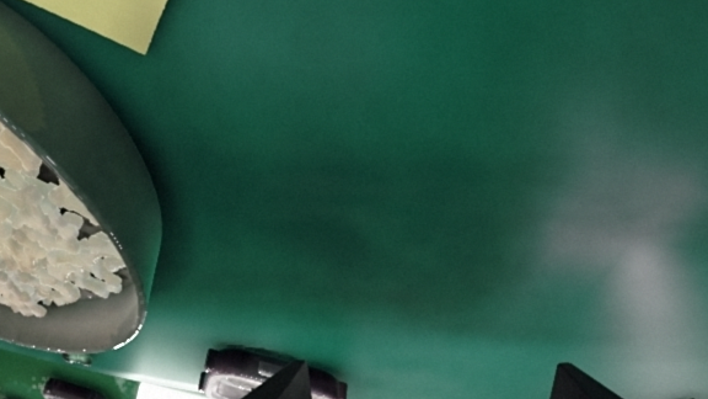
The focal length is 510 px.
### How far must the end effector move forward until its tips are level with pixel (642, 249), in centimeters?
1.3 cm

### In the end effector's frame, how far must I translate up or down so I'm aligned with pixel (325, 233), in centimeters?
up: 3.2 cm

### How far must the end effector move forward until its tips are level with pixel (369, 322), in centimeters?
3.0 cm

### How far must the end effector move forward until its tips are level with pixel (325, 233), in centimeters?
1.2 cm

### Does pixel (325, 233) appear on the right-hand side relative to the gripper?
no

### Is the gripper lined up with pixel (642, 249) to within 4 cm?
no

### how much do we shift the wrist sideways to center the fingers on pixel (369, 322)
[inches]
left: 0.7 in

